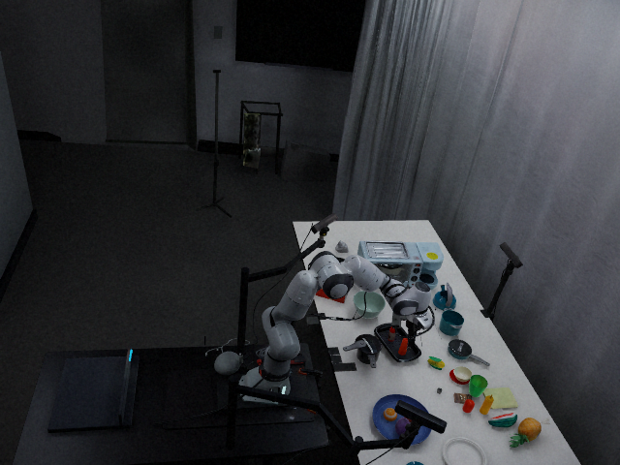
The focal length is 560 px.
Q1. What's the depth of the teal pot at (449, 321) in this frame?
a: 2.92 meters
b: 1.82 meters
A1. a

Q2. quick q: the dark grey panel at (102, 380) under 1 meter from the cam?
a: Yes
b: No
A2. b

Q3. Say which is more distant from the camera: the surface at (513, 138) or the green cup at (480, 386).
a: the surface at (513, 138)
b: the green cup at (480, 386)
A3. a

